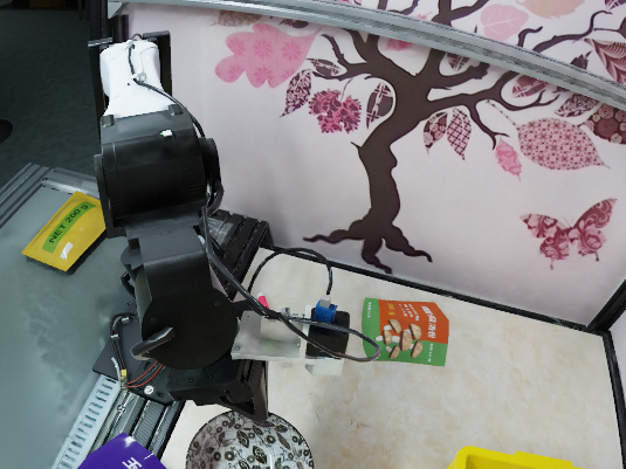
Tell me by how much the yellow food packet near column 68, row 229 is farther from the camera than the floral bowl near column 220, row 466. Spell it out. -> three hundred fifty-eight millimetres
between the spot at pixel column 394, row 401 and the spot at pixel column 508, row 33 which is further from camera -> the spot at pixel column 394, row 401
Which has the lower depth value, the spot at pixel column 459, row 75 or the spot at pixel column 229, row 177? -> the spot at pixel column 459, row 75
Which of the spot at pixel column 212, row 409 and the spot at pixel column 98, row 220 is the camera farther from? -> the spot at pixel column 98, row 220
